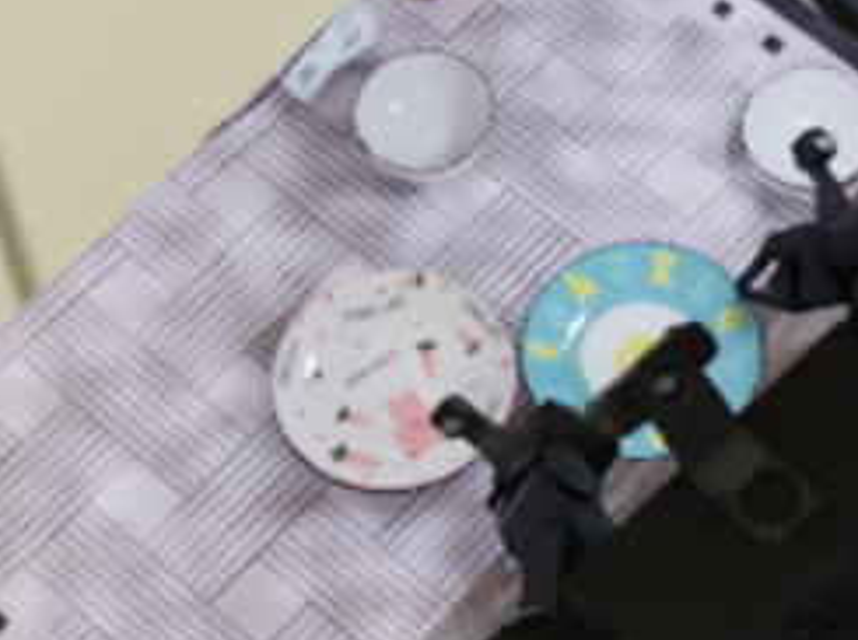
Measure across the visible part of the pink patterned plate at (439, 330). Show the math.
Physical span ≈ 19.7 cm
Edges: (269, 379), (513, 379)
Span in pixels = 513 − 269 = 244 px
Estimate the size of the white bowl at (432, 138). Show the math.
Physical span ≈ 11.6 cm
Edges: (353, 115), (492, 115)
Span in pixels = 492 − 353 = 139 px
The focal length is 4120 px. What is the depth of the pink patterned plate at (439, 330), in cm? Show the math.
Depth = focal length × physical span ÷ span in pixels = 4120 × 19.7 ÷ 244 = 332.6 cm
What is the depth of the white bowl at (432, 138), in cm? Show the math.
Depth = focal length × physical span ÷ span in pixels = 4120 × 11.6 ÷ 139 = 343.8 cm
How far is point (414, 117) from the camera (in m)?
3.459
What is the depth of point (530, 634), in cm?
263.5
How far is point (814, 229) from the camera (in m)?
3.253
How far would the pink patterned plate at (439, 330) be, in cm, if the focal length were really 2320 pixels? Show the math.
Depth = focal length × physical span ÷ span in pixels = 2320 × 19.7 ÷ 244 = 187.3 cm
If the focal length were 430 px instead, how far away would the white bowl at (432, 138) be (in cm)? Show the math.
Depth = focal length × physical span ÷ span in pixels = 430 × 11.6 ÷ 139 = 35.9 cm
